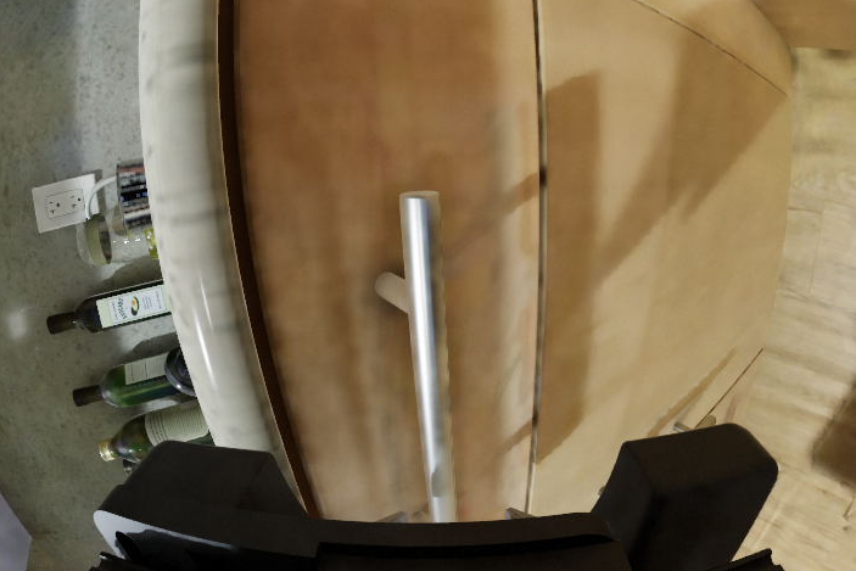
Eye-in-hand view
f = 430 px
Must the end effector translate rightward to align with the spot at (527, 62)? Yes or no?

Yes

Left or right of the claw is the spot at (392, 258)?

left

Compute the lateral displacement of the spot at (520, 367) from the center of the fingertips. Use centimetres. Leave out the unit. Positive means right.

3.4

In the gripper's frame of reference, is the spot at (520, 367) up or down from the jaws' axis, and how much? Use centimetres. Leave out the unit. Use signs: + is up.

2.2

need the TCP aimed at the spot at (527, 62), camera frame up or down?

up

